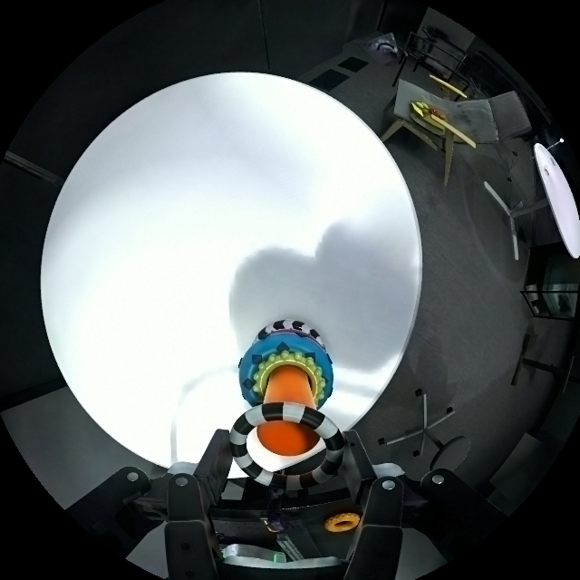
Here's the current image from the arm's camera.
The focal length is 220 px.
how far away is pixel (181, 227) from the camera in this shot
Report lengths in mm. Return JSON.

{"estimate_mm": 310}

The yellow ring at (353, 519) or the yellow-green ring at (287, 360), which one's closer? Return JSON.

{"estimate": "yellow-green ring"}

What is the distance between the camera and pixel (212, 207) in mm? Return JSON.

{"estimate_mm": 310}

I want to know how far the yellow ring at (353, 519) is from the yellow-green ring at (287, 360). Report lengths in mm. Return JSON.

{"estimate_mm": 520}

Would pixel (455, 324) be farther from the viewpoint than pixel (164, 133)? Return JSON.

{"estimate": true}

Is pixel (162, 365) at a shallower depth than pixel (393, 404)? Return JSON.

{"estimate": true}

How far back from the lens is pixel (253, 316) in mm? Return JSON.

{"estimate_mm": 307}

